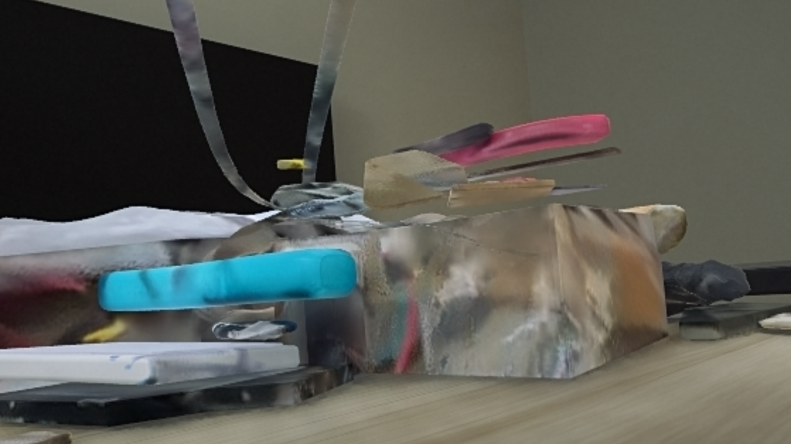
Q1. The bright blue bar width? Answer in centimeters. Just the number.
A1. 1.6

